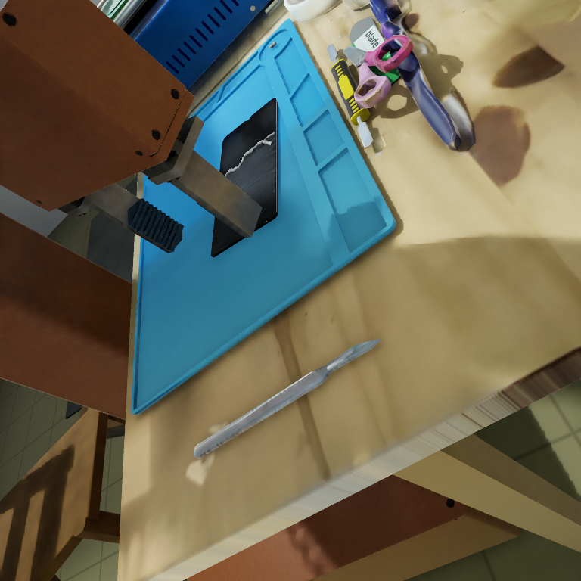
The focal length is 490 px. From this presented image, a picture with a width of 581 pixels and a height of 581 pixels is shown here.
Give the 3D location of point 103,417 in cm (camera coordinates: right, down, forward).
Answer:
(-39.6, 27.0, 104.6)

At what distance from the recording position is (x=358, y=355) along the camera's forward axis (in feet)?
0.91

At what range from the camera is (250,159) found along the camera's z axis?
0.46 meters

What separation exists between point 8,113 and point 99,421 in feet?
2.96

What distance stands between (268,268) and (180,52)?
1.335ft

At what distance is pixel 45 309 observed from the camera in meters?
0.57

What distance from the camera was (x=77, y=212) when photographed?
0.35 m

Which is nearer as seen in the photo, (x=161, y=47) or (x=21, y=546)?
(x=161, y=47)

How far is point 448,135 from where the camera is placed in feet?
0.98

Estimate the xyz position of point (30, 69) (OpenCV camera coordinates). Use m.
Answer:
(-0.111, -0.094, 0.212)

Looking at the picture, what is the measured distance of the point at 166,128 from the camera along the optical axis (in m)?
0.25

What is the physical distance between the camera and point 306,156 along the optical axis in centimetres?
40.0

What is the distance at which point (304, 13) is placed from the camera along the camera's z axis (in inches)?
20.64

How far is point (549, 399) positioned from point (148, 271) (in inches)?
30.18

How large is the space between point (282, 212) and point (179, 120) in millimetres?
148

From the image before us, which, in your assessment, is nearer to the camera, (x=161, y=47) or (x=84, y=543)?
(x=161, y=47)

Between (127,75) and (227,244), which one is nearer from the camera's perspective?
(127,75)
